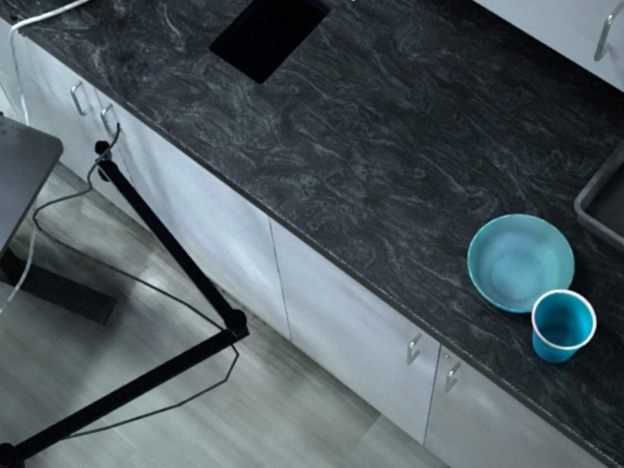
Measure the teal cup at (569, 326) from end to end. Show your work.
Actual size ≈ 9.3 cm
Opposite edges: (533, 326), (595, 326)
Apparent size = 595 - 533 = 62 px
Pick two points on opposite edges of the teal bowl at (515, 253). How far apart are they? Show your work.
Actual size ≈ 16.7 cm
Opposite edges: (476, 287), (562, 234)
Apparent size = √((562 - 476)² + (287 - 234)²) = 101 px
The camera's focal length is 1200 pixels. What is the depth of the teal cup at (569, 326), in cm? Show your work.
Distance = focal length · actual size / apparent size = 1200 · 9.3 / 62 = 180.0 cm
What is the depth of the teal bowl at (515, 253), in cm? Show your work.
Distance = focal length · actual size / apparent size = 1200 · 16.7 / 101 = 198.4 cm
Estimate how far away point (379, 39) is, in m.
2.206
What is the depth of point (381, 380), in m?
2.478
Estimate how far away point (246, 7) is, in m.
2.265
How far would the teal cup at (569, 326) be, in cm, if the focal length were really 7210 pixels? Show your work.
Distance = focal length · actual size / apparent size = 7210 · 9.3 / 62 = 1081.5 cm
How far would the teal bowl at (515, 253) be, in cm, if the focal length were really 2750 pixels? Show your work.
Distance = focal length · actual size / apparent size = 2750 · 16.7 / 101 = 454.7 cm
